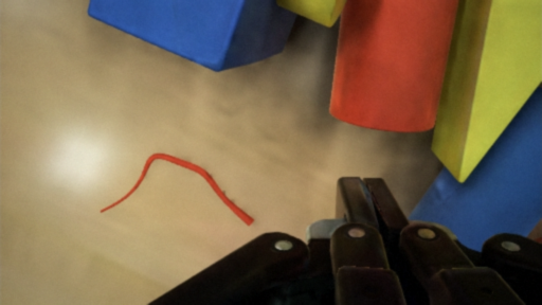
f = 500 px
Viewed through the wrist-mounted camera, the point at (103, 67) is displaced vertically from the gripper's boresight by 4 cm up.
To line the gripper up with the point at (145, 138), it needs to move 8 cm left.
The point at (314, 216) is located 5 cm from the end effector's fingertips.
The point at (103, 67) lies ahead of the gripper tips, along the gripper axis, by 5 cm.
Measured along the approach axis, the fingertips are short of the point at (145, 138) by 4 cm.
